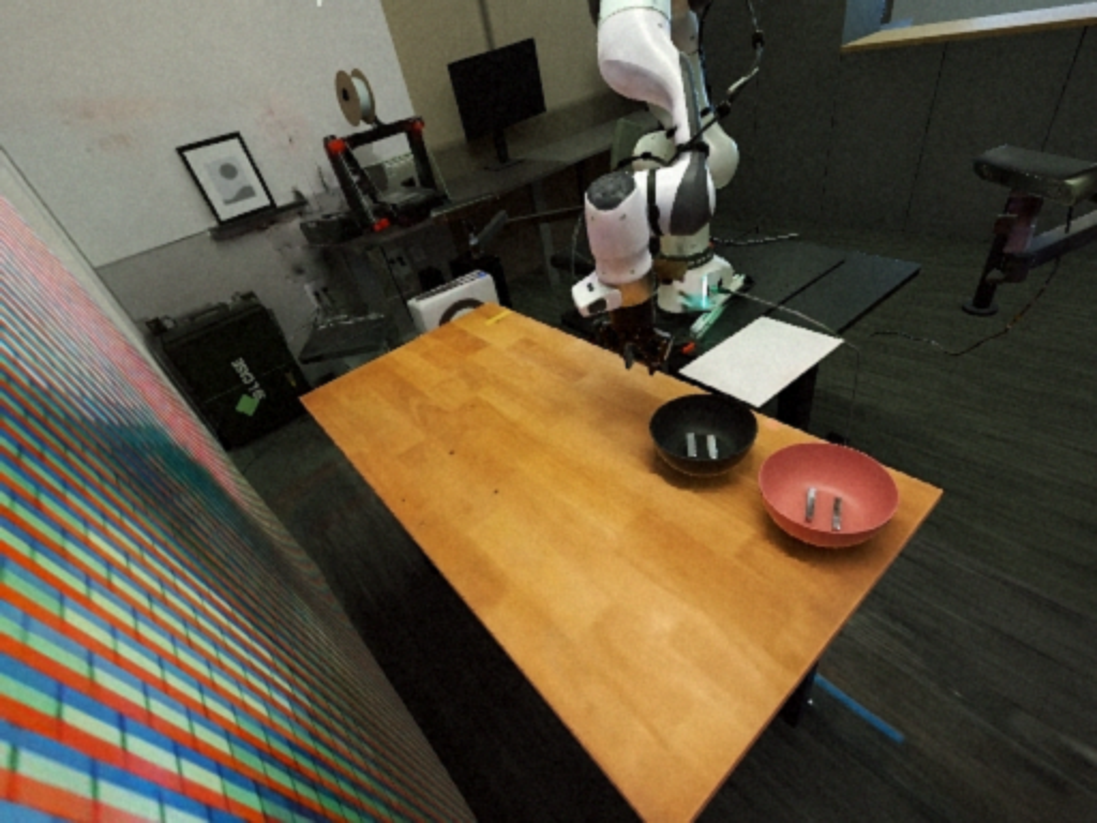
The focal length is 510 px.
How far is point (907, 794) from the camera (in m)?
1.038
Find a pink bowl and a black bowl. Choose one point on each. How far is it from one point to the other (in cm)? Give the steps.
Pink bowl: pixel (776, 485), depth: about 77.1 cm
Black bowl: pixel (665, 427), depth: about 90.6 cm
Offset across the image: about 16.1 cm
Depth offset = 90.6 - 77.1 = 13.5 cm
Straight-line distance = sqrt(offset across the image^2 + depth offset^2) = sqrt(16.1^2 + 13.5^2) = 21.0 cm
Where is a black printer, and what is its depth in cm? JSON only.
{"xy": [386, 211], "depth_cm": 237.8}
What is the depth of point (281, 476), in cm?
228.0
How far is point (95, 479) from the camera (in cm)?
50.0
